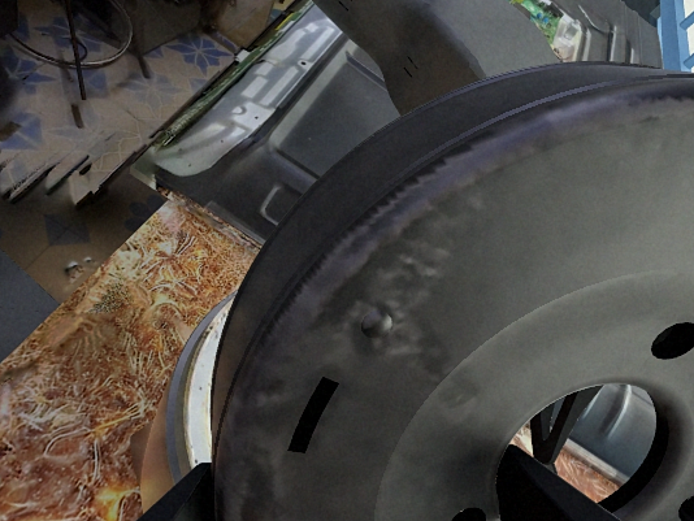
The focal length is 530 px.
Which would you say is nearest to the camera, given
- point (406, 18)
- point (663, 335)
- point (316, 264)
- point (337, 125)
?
point (316, 264)

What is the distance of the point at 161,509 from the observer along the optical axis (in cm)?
8.7

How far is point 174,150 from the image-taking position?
47.4 centimetres

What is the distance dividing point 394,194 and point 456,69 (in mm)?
344

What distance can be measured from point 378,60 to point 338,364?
1.343 feet

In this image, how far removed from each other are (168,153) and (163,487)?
0.33m

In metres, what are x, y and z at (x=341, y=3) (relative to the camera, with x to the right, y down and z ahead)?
(-0.005, -0.206, 0.433)

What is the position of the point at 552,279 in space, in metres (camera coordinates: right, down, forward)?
(0.032, 0.003, 0.082)

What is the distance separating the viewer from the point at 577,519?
0.248ft

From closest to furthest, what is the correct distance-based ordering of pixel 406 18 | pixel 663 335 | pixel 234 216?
pixel 663 335
pixel 406 18
pixel 234 216

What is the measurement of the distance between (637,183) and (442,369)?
4.0 centimetres

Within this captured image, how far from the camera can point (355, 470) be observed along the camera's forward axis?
0.292ft

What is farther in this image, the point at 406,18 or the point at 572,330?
the point at 406,18

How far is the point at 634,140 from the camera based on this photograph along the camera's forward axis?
7.6 cm

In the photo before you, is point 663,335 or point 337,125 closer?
point 663,335

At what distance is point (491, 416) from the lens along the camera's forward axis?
97 mm

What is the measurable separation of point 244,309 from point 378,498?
41 millimetres

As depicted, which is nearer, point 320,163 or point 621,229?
point 621,229

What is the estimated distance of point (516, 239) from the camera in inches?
3.09

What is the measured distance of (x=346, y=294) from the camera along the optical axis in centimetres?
7.7

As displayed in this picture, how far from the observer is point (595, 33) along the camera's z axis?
969 millimetres

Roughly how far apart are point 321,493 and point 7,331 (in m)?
1.03

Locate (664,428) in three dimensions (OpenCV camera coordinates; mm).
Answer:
(67, 36, 113)
